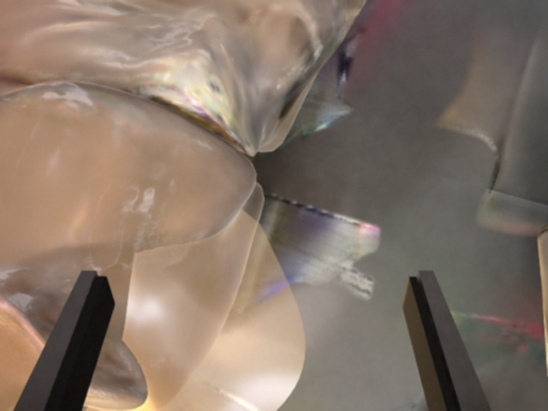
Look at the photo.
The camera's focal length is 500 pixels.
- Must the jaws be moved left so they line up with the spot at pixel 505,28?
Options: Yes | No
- No
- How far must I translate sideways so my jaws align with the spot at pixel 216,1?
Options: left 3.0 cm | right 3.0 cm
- left 3.0 cm
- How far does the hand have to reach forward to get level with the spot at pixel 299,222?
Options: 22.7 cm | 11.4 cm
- 22.7 cm
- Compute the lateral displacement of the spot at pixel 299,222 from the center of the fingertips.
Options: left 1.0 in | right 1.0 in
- right 1.0 in
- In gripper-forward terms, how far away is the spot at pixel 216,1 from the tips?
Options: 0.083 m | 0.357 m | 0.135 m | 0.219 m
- 0.219 m
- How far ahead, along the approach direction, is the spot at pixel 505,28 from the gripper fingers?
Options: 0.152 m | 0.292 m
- 0.292 m
